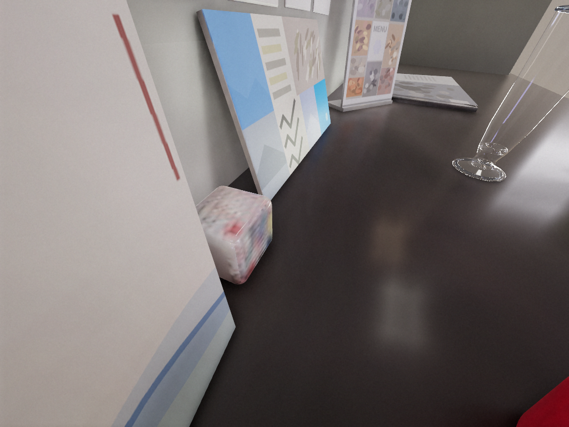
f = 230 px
Between the grey magazine at (447,95) and the point at (384,221), how far is it? Measure in cm. Answer: approximately 51.4 cm
Between the clear tall glass at (547,63) and the blue patterned panel at (289,85), how far is it? Measure in cm. Answer: approximately 22.5 cm
Between the point at (459,35) and the menu stand at (362,79), how far is it? Measure in cm. Answer: approximately 93.3 cm
Between the point at (275,296) and the point at (160,163), how far is it? Measure in cm. Answer: approximately 10.7 cm
Between the point at (207,70) and the point at (183,425), how far is it? Measure in cm. Answer: approximately 19.6 cm
